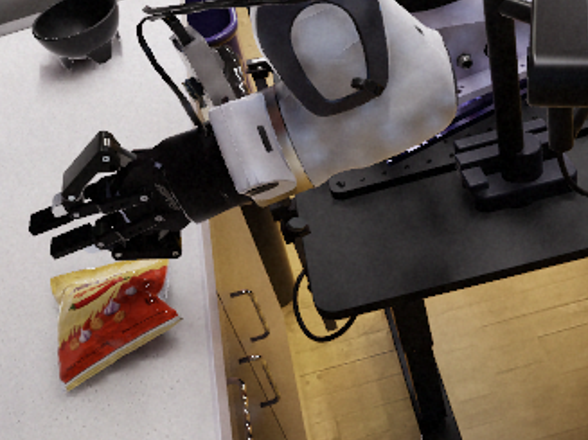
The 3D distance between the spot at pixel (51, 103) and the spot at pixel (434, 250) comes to 54.4 centimetres.
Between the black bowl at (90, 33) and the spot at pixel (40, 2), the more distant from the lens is the spot at pixel (40, 2).
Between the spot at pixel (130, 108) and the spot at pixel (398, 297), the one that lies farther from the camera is the spot at pixel (130, 108).
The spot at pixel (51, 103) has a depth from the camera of 103.8 centimetres.
